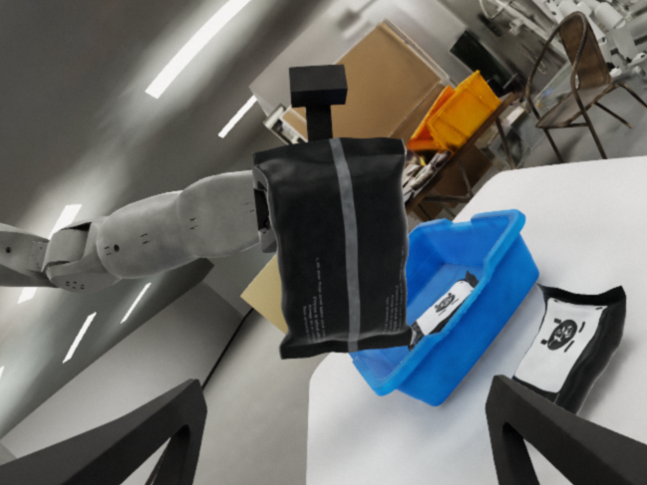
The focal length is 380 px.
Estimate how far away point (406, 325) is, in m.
0.223
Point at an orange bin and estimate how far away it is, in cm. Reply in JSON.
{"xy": [469, 108], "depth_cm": 128.1}
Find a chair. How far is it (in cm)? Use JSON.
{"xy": [585, 39], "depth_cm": 120.9}
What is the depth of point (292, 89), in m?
0.255
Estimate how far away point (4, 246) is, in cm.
46.8
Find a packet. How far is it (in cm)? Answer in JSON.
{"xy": [317, 209], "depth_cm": 18.8}
